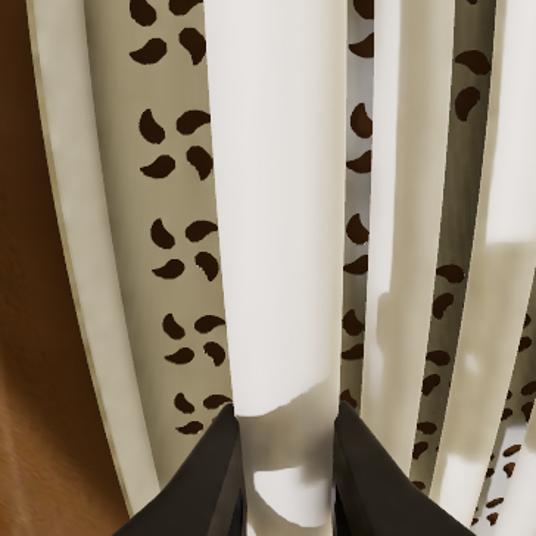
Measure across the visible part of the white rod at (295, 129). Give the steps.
True size ≈ 1.6 cm
Edges: (212, 131), (346, 128)
Apparent size = √((346 - 212)² + (131 - 128)²) = 134 px
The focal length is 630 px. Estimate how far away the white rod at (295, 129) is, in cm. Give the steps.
Distance = focal length × true size / apparent size = 630 × 1.6 / 134 = 7.5 cm
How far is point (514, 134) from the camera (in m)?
0.130
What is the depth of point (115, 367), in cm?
16.3
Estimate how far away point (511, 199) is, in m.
0.138
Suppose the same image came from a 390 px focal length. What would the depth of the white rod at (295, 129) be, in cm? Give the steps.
Distance = focal length × true size / apparent size = 390 × 1.6 / 134 = 4.7 cm
